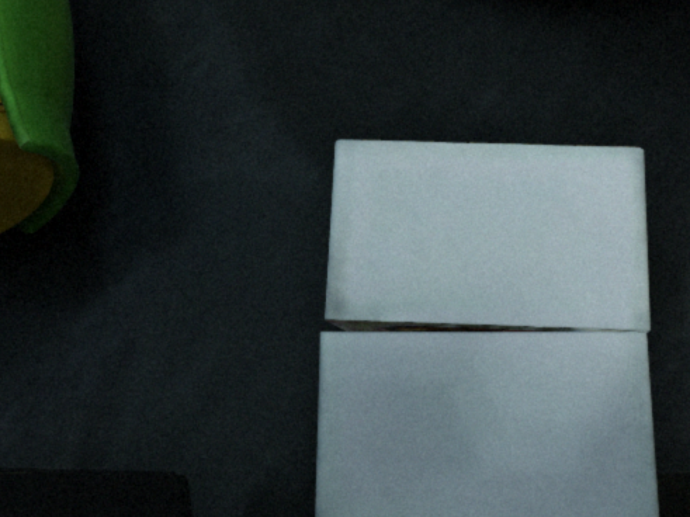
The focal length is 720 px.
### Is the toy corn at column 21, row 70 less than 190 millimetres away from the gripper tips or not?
Yes.

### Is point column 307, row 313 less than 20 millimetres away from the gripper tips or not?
No.

